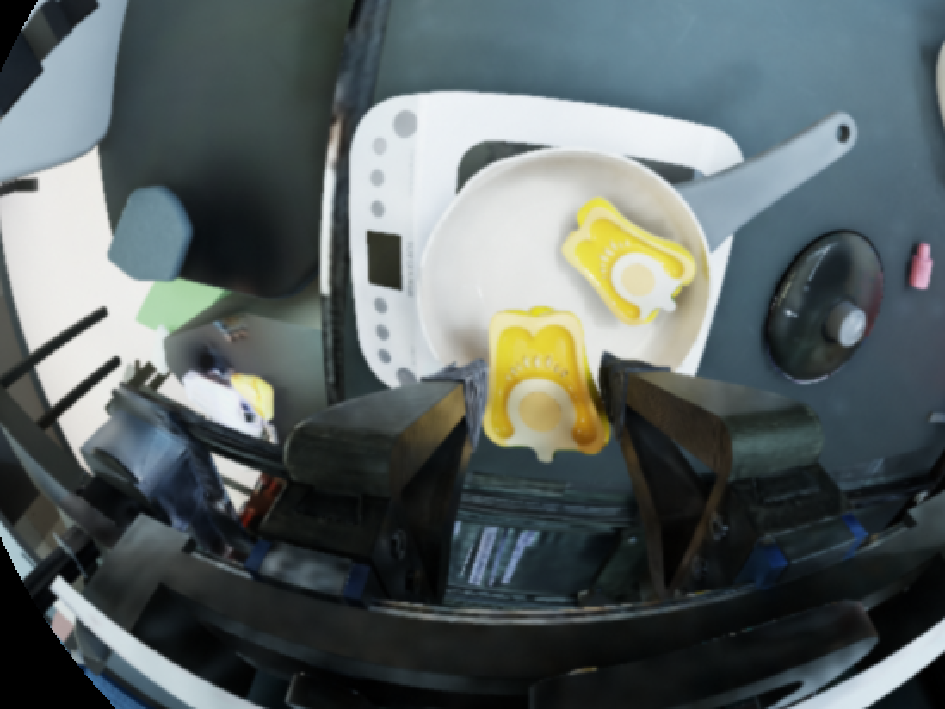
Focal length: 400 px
> lateral delta fingertips to the yellow food located at (636, 265)
Answer in centimetres.
3.6 right
> How deep is the yellow food located at (636, 265) relative to the fingertips, in the gripper's pointing direction in centimetres?
2.9
